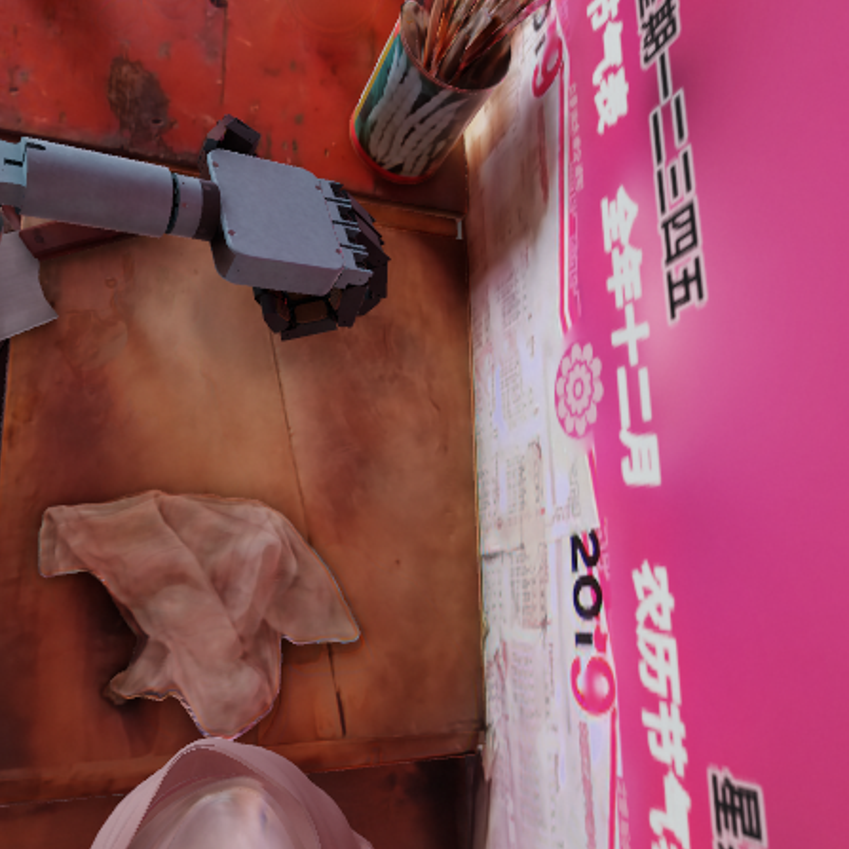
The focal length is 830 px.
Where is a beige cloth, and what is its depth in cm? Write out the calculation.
Position in the image: (175, 584)
Opposite edges: (136, 492), (269, 711)
Size in the image = √((269 − 136)² + (711 − 492)²) = 256 px
Real size ≈ 20.3 cm
Distance = focal length × real size ÷ size in the image = 830 × 20.3 ÷ 256 = 65.8 cm
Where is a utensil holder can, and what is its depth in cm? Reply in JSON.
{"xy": [397, 124], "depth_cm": 74.2}
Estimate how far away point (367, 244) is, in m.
0.68
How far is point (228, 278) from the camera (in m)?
0.58
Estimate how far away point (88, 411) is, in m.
0.67
